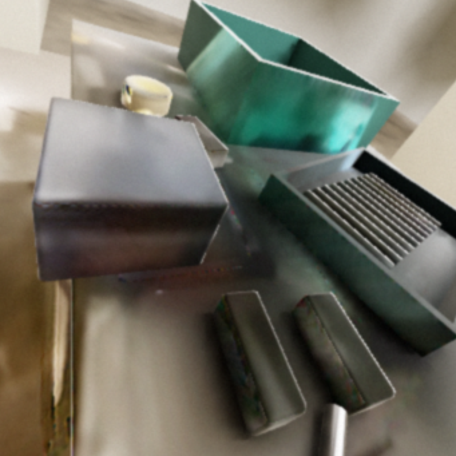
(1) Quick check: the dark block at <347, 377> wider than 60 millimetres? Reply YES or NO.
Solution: NO
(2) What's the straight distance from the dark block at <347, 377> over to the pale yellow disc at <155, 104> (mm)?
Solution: 360
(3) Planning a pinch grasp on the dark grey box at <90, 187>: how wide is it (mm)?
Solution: 112
